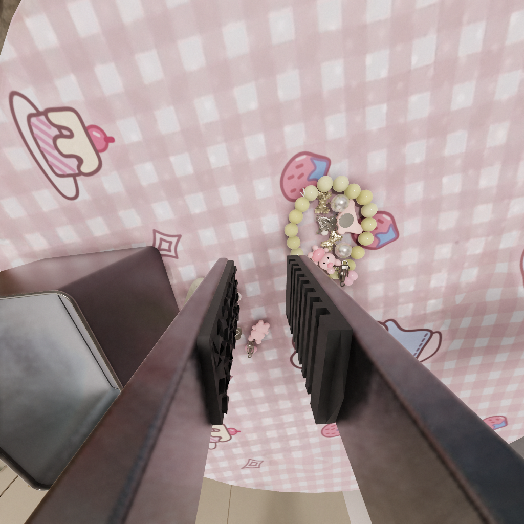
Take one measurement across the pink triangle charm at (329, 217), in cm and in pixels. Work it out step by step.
True size ~ 2.8 cm
Edge pixels: (315, 219), (356, 216)
Apparent size = sqrt((356 - 315)**2 + (219 - 216)**2) = 41 px
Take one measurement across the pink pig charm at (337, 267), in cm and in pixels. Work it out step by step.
True size ~ 3.7 cm
Edge pixels: (312, 246), (353, 281)
Apparent size = sqrt((353 - 312)**2 + (281 - 246)**2) = 54 px
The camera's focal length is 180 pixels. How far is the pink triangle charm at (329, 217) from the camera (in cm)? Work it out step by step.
Distance from the camera = focal length * true size / apparent size = 180 * 2.8 / 41 = 12.3 cm
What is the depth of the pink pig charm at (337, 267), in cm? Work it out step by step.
Distance from the camera = focal length * true size / apparent size = 180 * 3.7 / 54 = 12.3 cm
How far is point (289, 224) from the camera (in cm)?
12.4
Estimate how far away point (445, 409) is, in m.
0.018
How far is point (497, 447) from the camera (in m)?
0.015
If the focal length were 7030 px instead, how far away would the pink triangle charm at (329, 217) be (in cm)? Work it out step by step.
Distance from the camera = focal length * true size / apparent size = 7030 * 2.8 / 41 = 480.1 cm
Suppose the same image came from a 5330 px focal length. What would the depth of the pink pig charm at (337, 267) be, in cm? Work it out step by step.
Distance from the camera = focal length * true size / apparent size = 5330 * 3.7 / 54 = 365.2 cm
